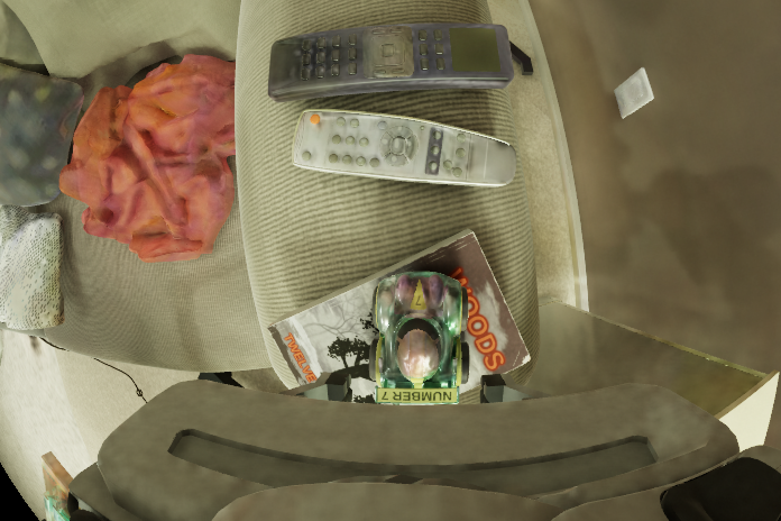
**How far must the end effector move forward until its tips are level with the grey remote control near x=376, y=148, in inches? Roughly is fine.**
3 in from the fingertips.

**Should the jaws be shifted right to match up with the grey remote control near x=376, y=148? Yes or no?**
no

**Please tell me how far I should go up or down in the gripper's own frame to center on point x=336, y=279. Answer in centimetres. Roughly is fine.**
It's 4 cm up.

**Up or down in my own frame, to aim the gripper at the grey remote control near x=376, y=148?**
You'd move up.

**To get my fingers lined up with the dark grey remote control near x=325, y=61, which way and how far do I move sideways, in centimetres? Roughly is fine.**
Roughly 7 cm to the left.

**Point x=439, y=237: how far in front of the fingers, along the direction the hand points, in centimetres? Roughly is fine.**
Estimated 9 cm.

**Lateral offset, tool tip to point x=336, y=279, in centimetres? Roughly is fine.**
About 7 cm to the left, I think.

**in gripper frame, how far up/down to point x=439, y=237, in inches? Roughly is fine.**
Move the gripper 3 in up.

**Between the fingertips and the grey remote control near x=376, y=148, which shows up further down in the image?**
In the image, the fingertips appear further down.

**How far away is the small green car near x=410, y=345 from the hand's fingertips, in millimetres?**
Distance is 25 mm.

